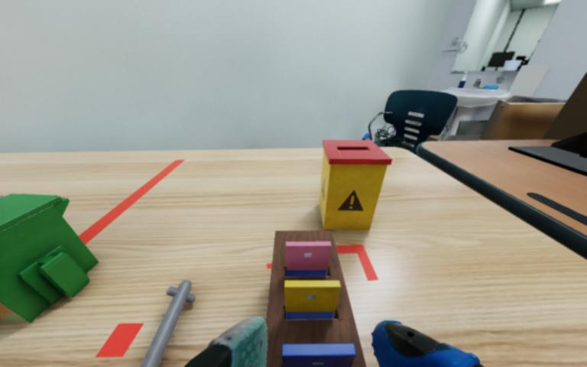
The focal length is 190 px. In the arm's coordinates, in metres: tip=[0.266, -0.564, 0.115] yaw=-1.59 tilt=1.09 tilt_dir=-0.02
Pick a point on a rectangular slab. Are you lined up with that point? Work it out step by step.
Rectangular slab: pixel (310, 300)
Going straight down, the gripper lands at: (316, 335)
Error right in the picture ≈ -0.002 m
Error up in the picture ≈ 0.008 m
Picture right, in the arm's axes = (cos(yaw), sin(yaw)) = (cos(-1.59), sin(-1.59)) = (-0.019, -1.000)
Picture up, in the arm's axes = (-sin(yaw), cos(yaw)) = (1.000, -0.019)
Move = error right · picture right + error up · picture up = -0.002 · (-0.019, -1.000) + 0.008 · (1.000, -0.019) = (0.008, 0.002) m
Target = tip + move = (0.266, -0.564) + (0.008, 0.002) = (0.274, -0.562) m
Length of the move = √(0.008² + 0.002²) = 0.008 m
Lined up (within 0.02 m)? 0.008 < 0.02, so yes
